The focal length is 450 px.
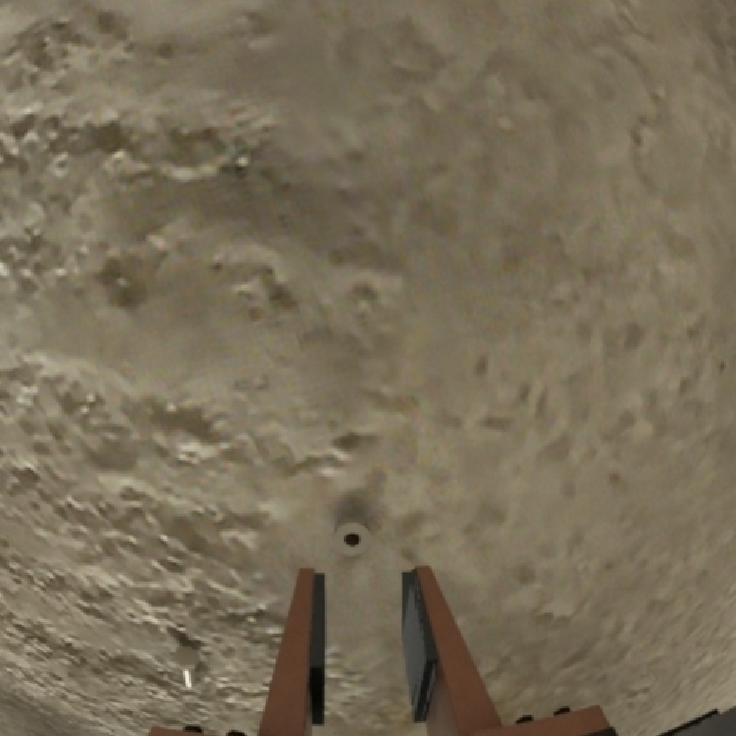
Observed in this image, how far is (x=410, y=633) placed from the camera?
10.7cm

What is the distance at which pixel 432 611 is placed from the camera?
3.90 inches

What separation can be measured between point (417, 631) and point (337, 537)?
63mm

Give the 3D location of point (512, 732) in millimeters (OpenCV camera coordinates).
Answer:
(27, 62, 57)

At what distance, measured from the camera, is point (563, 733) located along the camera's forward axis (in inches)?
2.18

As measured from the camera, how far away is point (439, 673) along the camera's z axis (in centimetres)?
8.2

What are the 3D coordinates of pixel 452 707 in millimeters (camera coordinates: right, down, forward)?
(18, 65, 69)

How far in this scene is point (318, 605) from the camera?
101 millimetres

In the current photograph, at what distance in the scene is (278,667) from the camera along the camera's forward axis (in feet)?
0.258

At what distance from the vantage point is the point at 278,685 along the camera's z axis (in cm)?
7.4

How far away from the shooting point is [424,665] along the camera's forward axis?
8.4 centimetres

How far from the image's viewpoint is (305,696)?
7.1 centimetres

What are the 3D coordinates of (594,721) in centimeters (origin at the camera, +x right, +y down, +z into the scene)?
(4.3, 6.3, 5.7)
